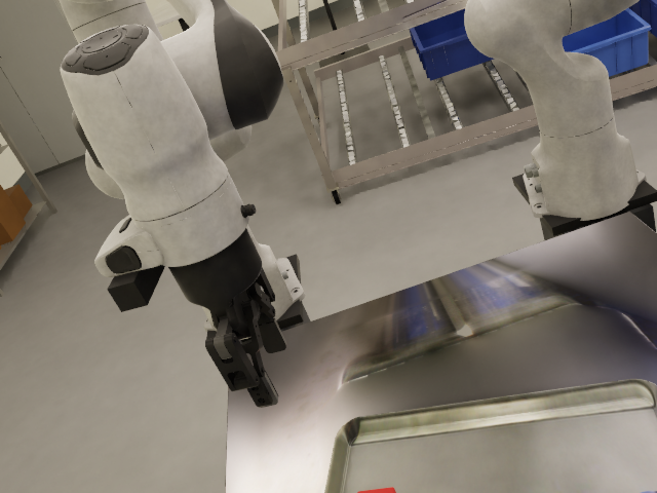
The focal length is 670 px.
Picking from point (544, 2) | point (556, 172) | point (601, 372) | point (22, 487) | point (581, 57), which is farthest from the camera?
point (22, 487)

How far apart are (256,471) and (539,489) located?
1.097 ft

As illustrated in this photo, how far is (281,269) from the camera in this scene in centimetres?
124.3

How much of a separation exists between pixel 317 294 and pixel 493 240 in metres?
0.664

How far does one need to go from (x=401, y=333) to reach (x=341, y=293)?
1496mm

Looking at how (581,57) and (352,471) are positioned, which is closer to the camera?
(352,471)

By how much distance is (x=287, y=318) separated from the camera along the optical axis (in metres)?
1.107

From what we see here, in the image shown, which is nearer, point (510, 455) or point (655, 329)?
point (510, 455)

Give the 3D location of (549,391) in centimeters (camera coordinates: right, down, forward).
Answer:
(24.2, 15.9, 72.9)

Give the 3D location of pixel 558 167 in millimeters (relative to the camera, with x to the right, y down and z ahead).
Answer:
(359, -122, 1039)

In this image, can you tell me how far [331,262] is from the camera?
2634 mm

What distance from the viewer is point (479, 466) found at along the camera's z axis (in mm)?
700

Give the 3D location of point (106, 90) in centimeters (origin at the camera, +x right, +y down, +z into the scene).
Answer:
(-15.6, -10.9, 46.9)

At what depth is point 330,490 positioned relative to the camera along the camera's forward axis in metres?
0.725

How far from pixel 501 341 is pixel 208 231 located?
18.44 inches

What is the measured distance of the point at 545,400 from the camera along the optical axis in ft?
2.396

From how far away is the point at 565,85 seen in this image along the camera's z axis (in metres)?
0.955

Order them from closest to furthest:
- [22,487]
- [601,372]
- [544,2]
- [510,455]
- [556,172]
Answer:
[510,455]
[601,372]
[544,2]
[556,172]
[22,487]

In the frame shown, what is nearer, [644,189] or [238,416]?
[238,416]

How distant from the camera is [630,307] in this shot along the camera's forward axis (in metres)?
0.821

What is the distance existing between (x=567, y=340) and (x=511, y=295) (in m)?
0.123

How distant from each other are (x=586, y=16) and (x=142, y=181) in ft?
2.281

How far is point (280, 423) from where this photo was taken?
865 mm
